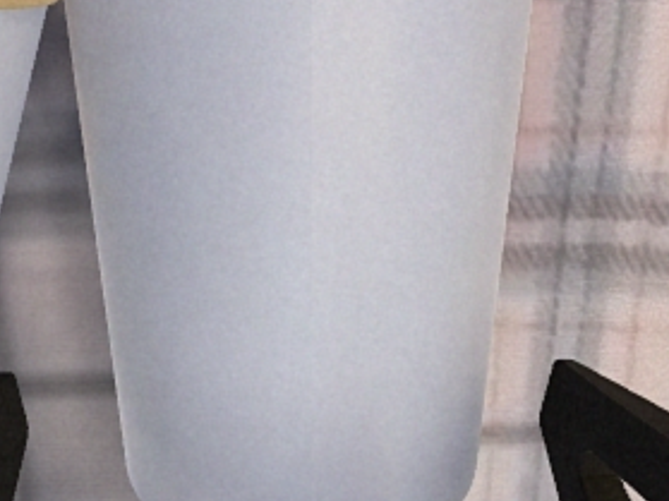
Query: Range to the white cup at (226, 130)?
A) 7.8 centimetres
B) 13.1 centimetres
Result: A
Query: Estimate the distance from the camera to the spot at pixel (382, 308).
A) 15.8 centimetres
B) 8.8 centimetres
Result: B
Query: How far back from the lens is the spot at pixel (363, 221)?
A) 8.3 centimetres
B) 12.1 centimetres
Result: A
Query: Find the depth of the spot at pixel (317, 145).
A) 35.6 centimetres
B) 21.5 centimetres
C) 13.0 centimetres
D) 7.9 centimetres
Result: D
